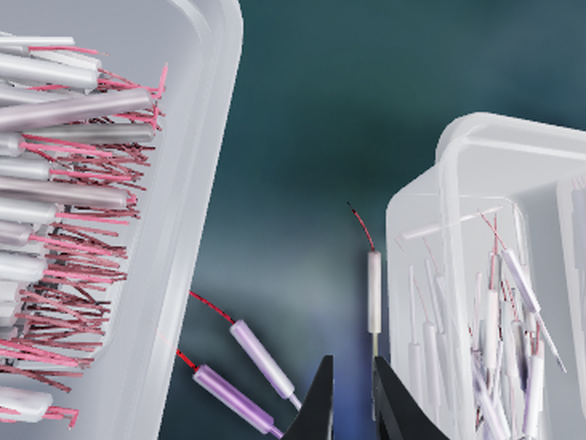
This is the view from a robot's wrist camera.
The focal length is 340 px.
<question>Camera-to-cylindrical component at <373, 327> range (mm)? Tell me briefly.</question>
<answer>Somewhere near 155 mm.</answer>
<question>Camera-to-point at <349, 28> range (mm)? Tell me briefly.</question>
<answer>Somewhere near 167 mm.</answer>
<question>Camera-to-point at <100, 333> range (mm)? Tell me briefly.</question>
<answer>Somewhere near 128 mm.</answer>
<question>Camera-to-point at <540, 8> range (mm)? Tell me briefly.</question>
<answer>Somewhere near 213 mm.</answer>
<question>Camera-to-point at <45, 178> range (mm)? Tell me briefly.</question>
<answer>Somewhere near 100 mm.</answer>
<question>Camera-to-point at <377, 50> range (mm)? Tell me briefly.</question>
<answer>Somewhere near 171 mm.</answer>
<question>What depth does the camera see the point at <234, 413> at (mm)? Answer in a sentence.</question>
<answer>It's about 143 mm away.</answer>
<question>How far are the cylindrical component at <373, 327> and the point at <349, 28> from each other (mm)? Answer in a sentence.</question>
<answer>I get 151 mm.</answer>
